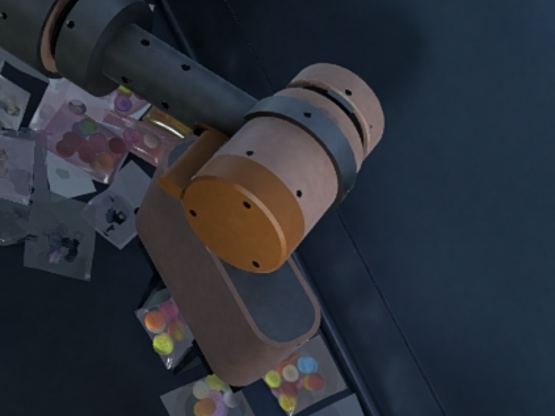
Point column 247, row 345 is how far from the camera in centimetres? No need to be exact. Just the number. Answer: 53
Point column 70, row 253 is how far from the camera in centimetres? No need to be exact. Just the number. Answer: 70
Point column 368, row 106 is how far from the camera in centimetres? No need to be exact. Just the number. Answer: 41
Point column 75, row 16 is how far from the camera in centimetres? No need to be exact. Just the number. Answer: 41
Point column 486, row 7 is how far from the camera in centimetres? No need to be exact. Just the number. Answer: 56
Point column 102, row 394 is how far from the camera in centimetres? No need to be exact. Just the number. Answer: 66
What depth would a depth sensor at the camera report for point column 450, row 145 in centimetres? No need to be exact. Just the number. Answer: 61
